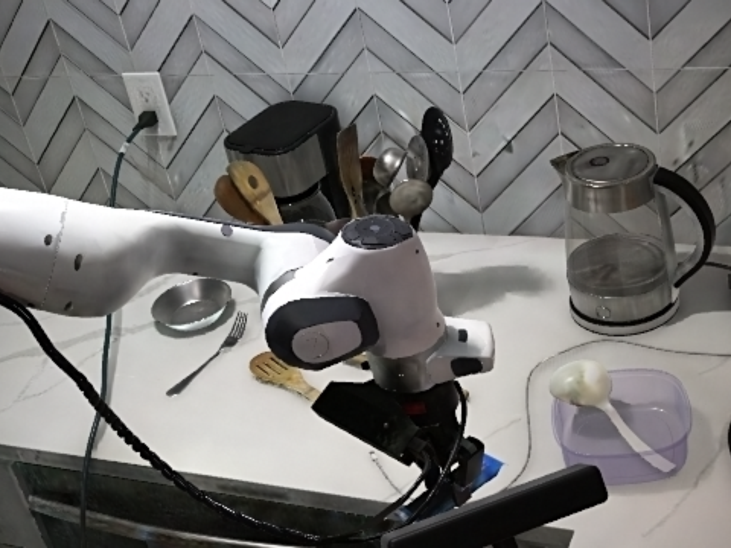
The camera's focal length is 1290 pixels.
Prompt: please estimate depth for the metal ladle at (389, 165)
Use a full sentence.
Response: The scene depth at the metal ladle at (389, 165) is 5.9 feet.

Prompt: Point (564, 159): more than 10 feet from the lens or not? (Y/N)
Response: N

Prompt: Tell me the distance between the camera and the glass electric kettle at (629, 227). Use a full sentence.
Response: The camera sees the glass electric kettle at (629, 227) at a depth of 5.7 feet.

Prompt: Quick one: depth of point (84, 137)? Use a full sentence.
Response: The estimated depth of point (84, 137) from the camera is 7.8 feet.

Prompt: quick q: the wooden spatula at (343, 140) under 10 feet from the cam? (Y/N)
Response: Y

